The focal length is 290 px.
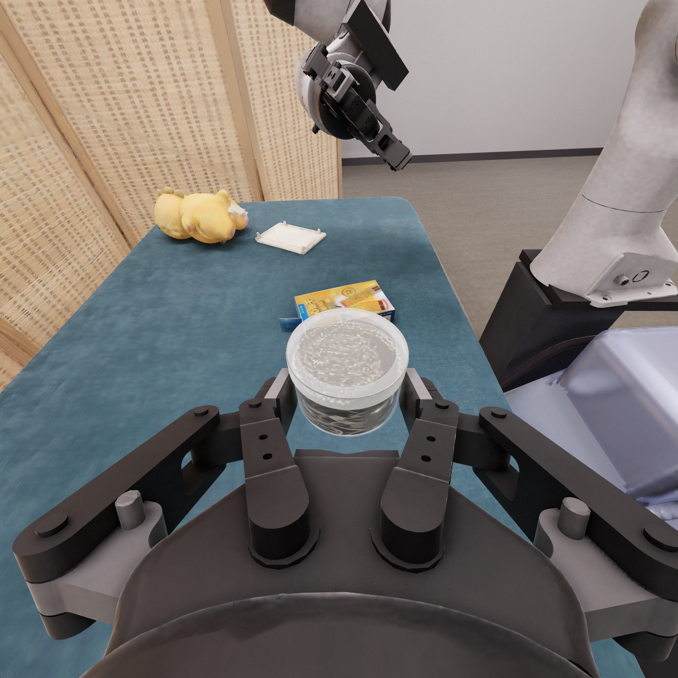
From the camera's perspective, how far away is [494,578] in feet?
0.168

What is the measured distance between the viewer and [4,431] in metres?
0.368

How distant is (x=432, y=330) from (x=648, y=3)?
0.492 meters

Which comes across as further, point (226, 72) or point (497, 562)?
point (226, 72)

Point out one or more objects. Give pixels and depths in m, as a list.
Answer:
- yellow plush toy [184, 214]: 0.626 m
- white flat rectangular slab [282, 238]: 0.689 m

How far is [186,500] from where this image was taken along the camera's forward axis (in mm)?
92

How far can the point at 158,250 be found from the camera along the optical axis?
0.678 m

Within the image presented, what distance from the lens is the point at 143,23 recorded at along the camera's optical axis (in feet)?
2.258

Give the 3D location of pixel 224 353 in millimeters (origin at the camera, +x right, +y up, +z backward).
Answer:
(-178, -23, -449)

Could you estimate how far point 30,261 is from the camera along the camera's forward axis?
2.356 ft

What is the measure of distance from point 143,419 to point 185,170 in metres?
0.866

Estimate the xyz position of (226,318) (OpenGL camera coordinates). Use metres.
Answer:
(-0.197, 0.036, -0.505)

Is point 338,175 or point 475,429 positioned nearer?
point 475,429

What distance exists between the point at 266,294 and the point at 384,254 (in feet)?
0.892

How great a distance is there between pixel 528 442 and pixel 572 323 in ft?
1.940

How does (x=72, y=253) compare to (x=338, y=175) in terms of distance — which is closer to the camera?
(x=72, y=253)

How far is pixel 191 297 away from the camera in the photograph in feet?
1.803

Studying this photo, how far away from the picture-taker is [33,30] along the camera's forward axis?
0.667 meters
